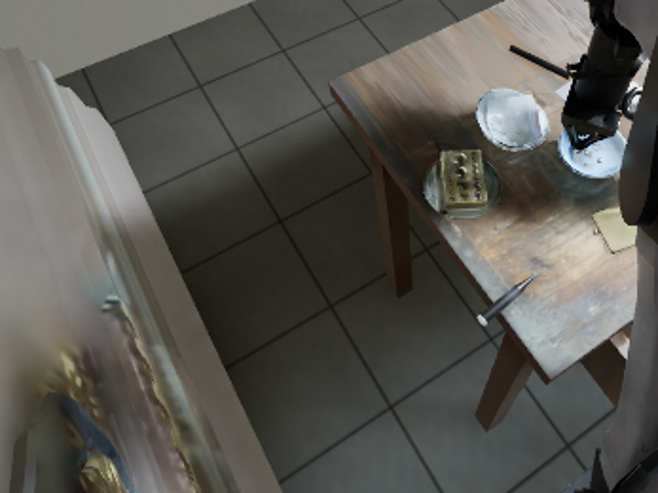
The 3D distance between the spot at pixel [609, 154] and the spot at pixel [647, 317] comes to 39.9 centimeters.
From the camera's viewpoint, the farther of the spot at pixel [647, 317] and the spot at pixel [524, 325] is the spot at pixel [524, 325].
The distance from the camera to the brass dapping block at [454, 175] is 69.7 centimeters.
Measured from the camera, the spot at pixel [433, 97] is 78.3 centimeters away.
